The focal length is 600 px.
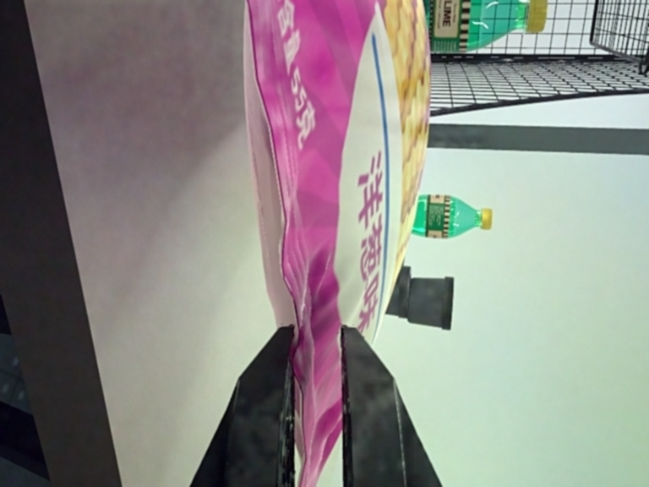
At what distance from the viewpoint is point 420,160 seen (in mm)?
156

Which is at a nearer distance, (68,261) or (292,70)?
(292,70)

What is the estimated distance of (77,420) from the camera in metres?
0.173

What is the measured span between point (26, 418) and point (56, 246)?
0.495m

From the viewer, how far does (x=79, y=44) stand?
0.146 m

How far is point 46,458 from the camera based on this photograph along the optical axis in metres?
0.182

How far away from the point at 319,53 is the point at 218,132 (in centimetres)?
14.8

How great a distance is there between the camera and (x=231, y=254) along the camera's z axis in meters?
0.261

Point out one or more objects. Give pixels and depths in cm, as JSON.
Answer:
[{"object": "green soda bottle", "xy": [457, 219], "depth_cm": 81.4}, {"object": "black wire rack", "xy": [488, 57], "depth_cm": 54.6}]

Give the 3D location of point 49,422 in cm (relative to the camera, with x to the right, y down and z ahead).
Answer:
(-8.0, 5.2, 17.6)

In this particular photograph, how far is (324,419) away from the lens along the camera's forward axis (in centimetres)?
13.9

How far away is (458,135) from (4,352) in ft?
3.304

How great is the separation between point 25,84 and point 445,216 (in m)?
0.717

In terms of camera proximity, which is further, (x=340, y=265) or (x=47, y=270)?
(x=47, y=270)

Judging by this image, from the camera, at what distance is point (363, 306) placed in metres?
0.136

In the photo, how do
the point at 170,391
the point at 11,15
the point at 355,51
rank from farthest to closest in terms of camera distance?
the point at 170,391, the point at 11,15, the point at 355,51

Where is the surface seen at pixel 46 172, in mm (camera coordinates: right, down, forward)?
(-65, -17, 142)

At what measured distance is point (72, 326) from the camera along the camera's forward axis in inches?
6.28
